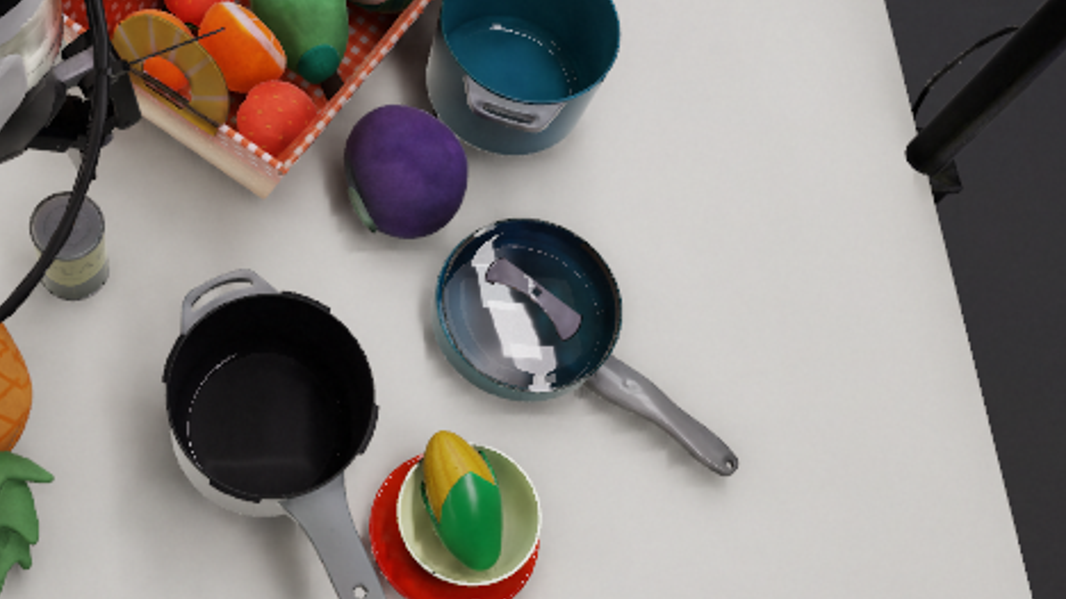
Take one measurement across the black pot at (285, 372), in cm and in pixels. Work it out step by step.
Real size ~ 10.6 cm
Edges: (173, 449), (368, 442)
Size in pixels = sqrt((368 - 173)**2 + (449 - 442)**2) = 195 px
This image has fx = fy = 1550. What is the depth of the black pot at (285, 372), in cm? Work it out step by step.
Depth = focal length * real size / size in pixels = 1550 * 10.6 / 195 = 84.3 cm
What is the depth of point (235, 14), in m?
0.948
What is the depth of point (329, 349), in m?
0.898
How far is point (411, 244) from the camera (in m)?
0.980
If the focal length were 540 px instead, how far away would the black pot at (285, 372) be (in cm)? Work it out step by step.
Depth = focal length * real size / size in pixels = 540 * 10.6 / 195 = 29.4 cm
